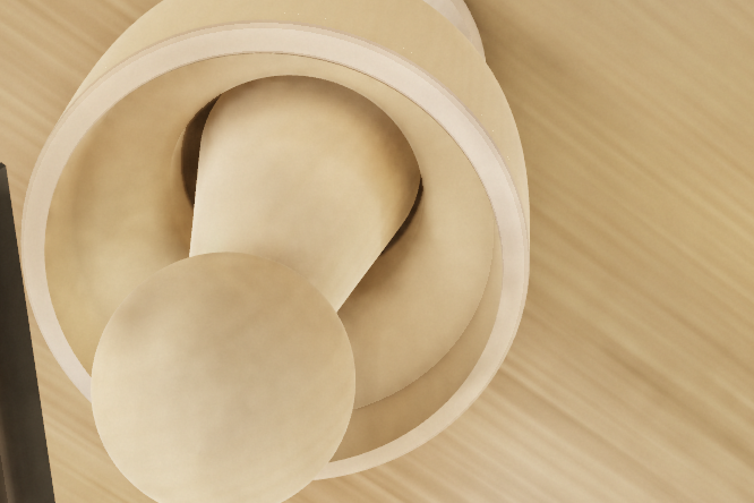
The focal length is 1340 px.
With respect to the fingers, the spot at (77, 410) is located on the left.
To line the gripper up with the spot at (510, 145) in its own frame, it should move 0.6 centimetres to the right and 1.1 centimetres down.
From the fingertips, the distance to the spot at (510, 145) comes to 5.5 centimetres.
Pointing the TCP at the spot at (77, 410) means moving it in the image down.
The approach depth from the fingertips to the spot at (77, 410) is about 10.1 centimetres.
